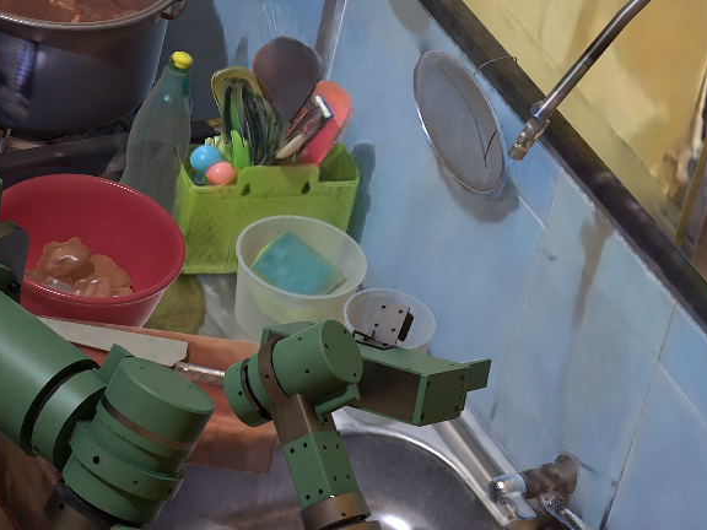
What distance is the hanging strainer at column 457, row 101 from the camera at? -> approx. 341 cm
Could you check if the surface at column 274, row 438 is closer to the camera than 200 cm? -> no
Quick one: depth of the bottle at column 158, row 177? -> approx. 353 cm
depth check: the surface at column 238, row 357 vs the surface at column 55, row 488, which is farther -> the surface at column 238, row 357
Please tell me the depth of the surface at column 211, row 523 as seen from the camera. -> approx. 343 cm
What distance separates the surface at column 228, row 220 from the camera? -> approx. 356 cm
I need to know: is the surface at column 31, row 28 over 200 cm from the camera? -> yes
